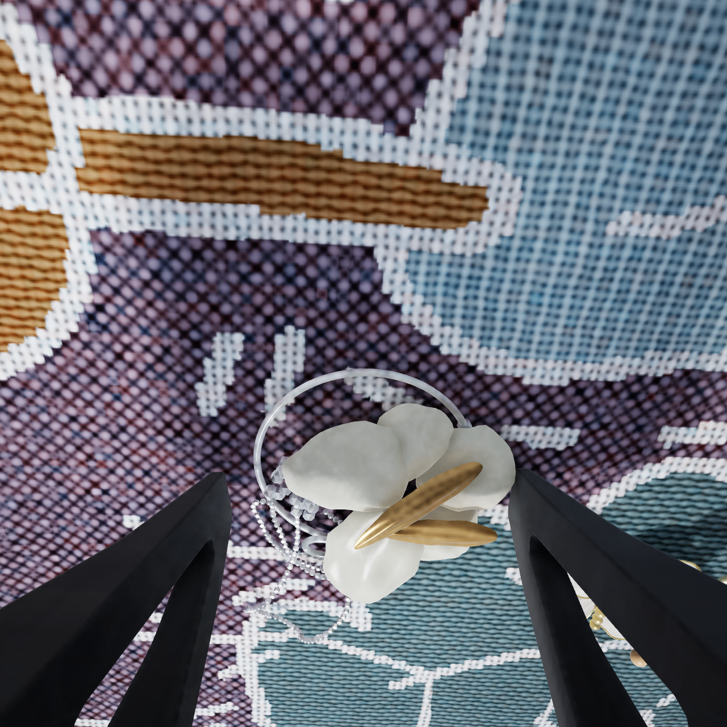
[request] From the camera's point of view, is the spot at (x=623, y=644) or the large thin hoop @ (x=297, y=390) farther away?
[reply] The spot at (x=623, y=644).
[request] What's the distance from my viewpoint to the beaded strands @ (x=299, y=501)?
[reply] About 12.1 centimeters.
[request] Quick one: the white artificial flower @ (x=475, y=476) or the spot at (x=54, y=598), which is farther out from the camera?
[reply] The white artificial flower @ (x=475, y=476).
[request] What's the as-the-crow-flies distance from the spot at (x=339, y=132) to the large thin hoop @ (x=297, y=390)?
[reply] About 5.1 centimeters.
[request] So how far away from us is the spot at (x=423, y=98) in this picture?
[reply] About 8.4 centimeters.
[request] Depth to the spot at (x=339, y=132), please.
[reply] About 8.7 centimeters.
